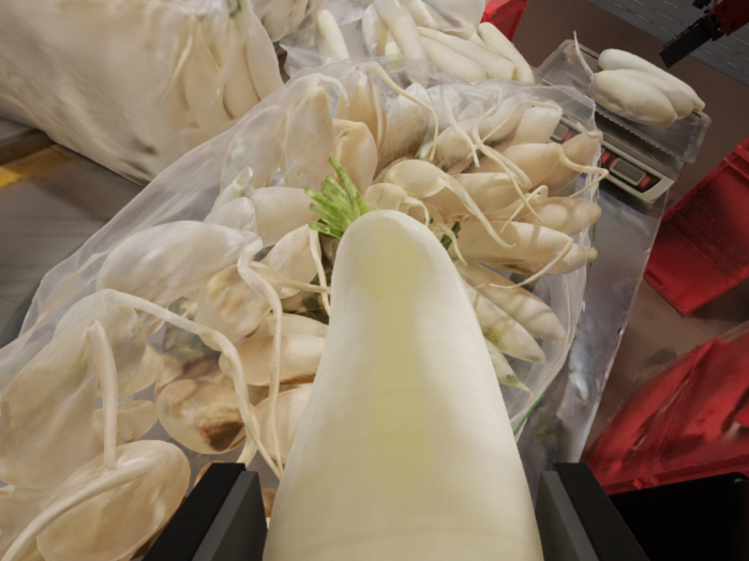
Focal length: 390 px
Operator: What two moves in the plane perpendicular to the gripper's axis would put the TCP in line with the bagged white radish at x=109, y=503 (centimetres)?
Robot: left by 13.1, down by 6.9
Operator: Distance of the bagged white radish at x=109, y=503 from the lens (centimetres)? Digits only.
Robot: 17.1
